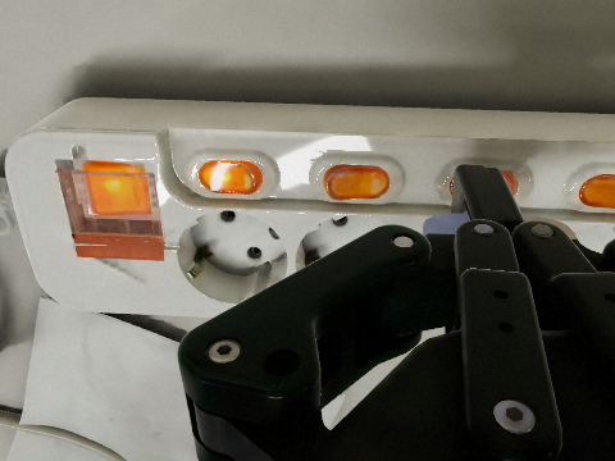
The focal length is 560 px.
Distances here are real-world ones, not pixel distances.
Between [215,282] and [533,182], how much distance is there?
0.119m

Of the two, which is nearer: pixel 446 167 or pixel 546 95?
pixel 446 167

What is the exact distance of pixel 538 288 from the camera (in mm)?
110

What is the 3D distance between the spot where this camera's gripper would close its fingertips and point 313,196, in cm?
5.2

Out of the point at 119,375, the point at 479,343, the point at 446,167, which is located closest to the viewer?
the point at 479,343

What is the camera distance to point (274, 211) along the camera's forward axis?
18.8cm

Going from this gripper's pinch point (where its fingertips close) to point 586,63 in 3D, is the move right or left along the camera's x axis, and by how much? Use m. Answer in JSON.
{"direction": "right", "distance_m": 0.048}

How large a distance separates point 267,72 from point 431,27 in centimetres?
6.0

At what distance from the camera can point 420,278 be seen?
0.390 ft

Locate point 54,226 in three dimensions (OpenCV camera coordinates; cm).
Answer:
(-8.7, -0.2, 19.7)

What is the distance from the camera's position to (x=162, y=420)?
0.960 ft

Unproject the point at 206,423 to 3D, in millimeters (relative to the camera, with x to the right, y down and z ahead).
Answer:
(-16, 31, 93)

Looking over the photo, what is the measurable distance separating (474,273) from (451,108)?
11.9cm

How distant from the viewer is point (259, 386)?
85mm

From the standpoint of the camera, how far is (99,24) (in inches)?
7.92

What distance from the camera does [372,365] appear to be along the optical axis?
0.398 feet

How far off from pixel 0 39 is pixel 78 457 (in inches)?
8.53

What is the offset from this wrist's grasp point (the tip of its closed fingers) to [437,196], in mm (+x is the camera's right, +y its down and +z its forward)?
(-6, 0, 18)

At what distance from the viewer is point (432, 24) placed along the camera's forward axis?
7.55 inches

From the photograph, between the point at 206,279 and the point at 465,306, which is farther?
the point at 206,279

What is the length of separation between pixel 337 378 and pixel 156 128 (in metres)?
0.107

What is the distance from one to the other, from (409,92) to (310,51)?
0.126 ft

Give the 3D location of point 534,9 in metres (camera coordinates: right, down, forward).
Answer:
(0.076, -0.074, 0.187)

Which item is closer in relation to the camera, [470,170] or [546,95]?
[470,170]

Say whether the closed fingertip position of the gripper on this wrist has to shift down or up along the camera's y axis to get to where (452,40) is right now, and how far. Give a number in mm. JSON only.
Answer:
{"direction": "up", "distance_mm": 55}

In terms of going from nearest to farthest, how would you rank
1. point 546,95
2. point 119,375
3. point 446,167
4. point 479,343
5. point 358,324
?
1. point 479,343
2. point 358,324
3. point 446,167
4. point 546,95
5. point 119,375

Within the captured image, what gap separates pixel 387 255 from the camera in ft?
0.375
